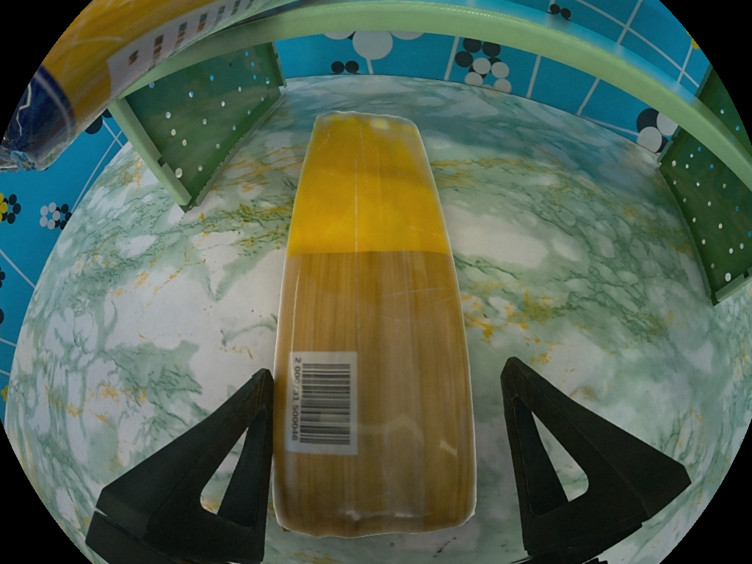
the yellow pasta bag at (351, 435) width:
76 millimeters
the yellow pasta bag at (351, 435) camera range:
85 millimeters
